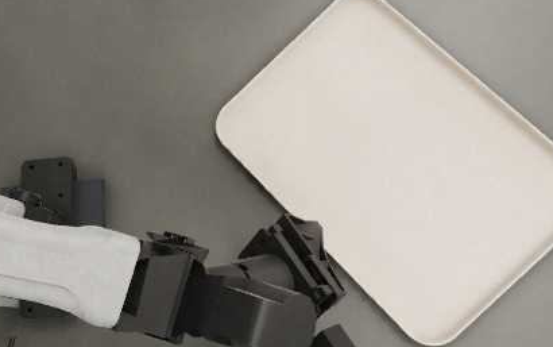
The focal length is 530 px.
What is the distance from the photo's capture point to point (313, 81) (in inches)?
26.54

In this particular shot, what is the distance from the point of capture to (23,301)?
0.613 metres

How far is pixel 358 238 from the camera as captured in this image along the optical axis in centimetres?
63.0

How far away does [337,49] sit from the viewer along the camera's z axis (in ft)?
2.232

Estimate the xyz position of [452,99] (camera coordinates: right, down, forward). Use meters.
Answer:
(0.205, -0.086, 0.657)

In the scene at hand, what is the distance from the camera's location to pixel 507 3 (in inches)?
26.88

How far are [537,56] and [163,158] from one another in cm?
46.6

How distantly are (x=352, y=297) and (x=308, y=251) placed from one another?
0.139m

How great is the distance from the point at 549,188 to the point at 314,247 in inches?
10.99

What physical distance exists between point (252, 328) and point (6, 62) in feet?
1.885

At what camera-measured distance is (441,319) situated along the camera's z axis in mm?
606

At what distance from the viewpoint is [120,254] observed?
351mm

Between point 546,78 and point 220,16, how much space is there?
40.4cm

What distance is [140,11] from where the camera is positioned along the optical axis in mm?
721

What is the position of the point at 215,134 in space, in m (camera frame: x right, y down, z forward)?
(-0.081, -0.049, 0.676)

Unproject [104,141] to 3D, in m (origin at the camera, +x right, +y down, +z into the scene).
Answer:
(-0.230, -0.043, 0.686)

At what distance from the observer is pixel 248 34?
2.300 ft

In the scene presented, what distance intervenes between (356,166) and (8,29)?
1.726ft
